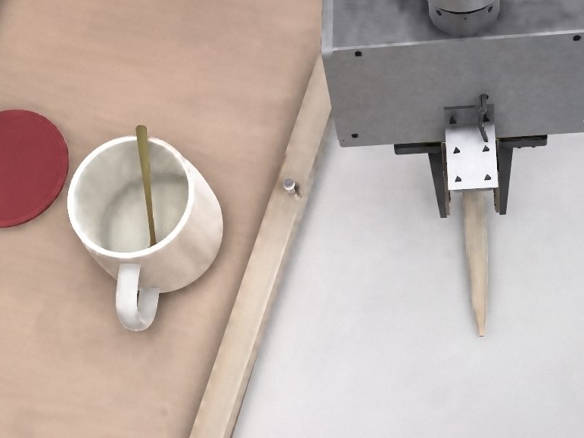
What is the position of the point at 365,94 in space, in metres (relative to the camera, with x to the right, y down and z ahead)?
(0.039, -0.067, 0.633)

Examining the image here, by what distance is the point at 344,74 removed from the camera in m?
0.62

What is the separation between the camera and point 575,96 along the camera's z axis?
0.63 m

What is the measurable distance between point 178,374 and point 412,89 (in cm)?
26.1

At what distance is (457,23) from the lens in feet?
1.94

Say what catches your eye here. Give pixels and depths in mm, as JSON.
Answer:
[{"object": "wooden stick", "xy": [473, 203], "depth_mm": 770}, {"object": "gold teaspoon", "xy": [144, 143], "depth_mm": 737}]

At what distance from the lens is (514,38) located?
592 millimetres

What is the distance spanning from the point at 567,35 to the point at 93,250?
1.027 feet

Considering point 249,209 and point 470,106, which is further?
point 249,209

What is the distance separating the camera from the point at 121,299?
0.72m

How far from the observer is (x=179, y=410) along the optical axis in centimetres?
76.1

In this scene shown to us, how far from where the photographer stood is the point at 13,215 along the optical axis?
0.82m

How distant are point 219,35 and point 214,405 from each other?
0.27 metres

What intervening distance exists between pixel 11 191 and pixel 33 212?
24 mm

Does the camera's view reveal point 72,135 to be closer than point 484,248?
No

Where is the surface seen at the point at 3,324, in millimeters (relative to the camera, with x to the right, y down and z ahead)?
(-195, 71, 799)

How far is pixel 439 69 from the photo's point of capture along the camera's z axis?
61.4cm

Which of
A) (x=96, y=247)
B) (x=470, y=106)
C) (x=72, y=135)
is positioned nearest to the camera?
(x=470, y=106)
